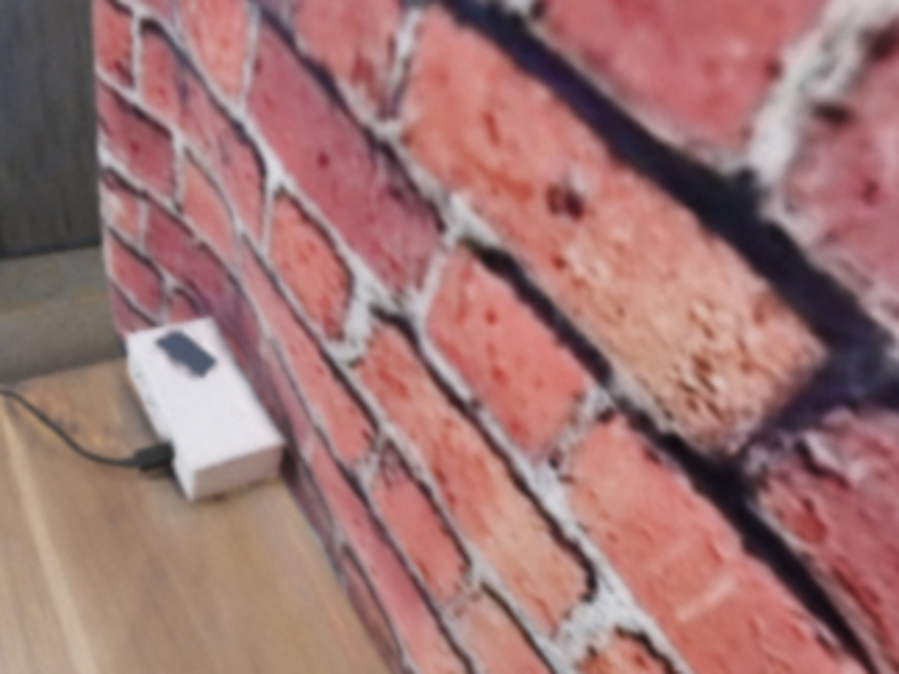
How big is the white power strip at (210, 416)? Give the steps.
Physical size ≈ 14.3 cm
Edges: (166, 327), (245, 485)
Size in the image = sqrt((245 - 166)^2 + (485 - 327)^2) = 177 px
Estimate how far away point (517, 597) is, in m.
0.327
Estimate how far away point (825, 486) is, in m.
0.184
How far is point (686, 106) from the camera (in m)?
0.185
